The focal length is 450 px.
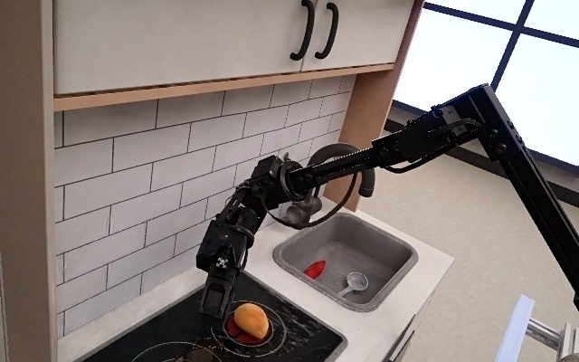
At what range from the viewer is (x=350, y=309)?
61.6cm

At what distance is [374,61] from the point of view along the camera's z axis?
26.87 inches

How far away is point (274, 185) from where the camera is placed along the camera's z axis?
20.15 inches

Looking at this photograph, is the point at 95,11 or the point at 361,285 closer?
the point at 95,11

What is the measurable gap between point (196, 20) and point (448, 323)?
1661 millimetres

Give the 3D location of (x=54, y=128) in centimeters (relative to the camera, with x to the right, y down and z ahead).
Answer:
(-19.4, -4.4, 36.9)

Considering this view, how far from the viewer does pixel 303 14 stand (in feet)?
1.575

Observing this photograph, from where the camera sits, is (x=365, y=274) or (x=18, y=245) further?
(x=365, y=274)

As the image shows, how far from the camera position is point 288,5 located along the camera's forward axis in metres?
0.451

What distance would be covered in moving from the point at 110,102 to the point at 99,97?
0.011 metres

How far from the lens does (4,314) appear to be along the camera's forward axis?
1.336 ft

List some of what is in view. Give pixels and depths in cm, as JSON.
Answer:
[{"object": "ladle", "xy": [360, 281], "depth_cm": 78.1}]

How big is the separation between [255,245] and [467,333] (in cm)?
130.9

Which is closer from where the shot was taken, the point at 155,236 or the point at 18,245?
the point at 18,245

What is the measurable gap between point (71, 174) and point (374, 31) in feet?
1.470

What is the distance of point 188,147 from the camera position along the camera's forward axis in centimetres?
51.4

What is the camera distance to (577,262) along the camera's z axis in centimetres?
35.7

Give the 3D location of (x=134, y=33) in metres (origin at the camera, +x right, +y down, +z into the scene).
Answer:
(-0.111, -0.105, 0.319)
